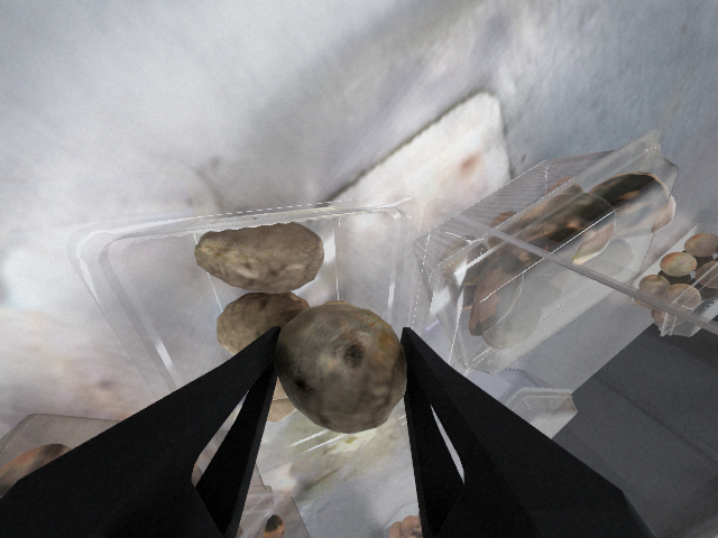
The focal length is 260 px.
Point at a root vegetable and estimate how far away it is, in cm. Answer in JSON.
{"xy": [344, 370], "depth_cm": 8.0}
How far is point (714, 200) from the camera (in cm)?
36.5
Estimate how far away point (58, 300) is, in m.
0.12
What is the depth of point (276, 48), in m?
0.11
